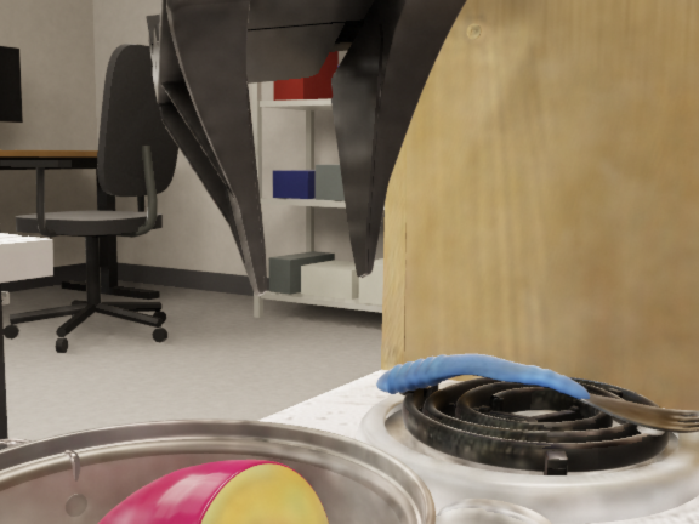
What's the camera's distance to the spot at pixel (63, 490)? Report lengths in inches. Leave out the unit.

7.6

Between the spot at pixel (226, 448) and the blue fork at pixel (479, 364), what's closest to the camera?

spot at pixel (226, 448)

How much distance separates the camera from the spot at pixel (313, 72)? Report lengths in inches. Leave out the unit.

12.8

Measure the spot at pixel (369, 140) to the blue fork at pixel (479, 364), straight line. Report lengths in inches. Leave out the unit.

3.8

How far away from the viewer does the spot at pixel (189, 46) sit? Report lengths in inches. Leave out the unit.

9.3

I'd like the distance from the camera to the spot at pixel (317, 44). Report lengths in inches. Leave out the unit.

11.7

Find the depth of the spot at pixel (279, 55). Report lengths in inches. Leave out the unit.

11.8

